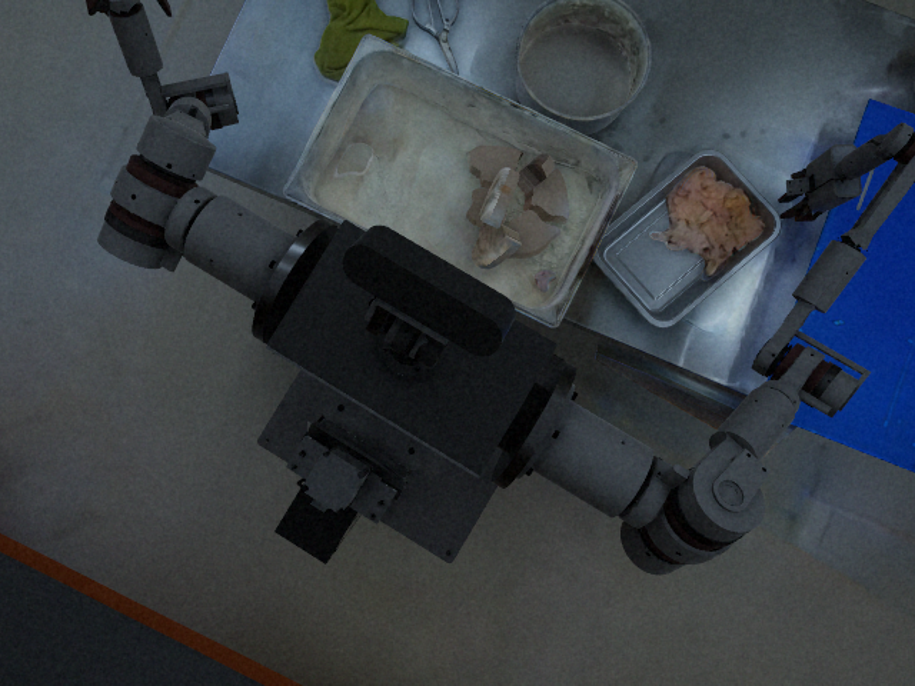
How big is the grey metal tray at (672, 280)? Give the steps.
Real size ≈ 31.2 cm
Opposite edges: (620, 292), (750, 182)
Size in pixels = √((750 - 620)² + (292 - 182)²) = 170 px
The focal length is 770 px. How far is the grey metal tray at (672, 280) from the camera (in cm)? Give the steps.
Distance from the camera = focal length · real size / size in pixels = 770 · 31.2 / 170 = 141.3 cm
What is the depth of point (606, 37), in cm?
145.9
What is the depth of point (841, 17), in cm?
146.4
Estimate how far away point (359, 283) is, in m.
0.673
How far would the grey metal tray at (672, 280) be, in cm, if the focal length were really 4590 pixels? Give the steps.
Distance from the camera = focal length · real size / size in pixels = 4590 · 31.2 / 170 = 842.4 cm
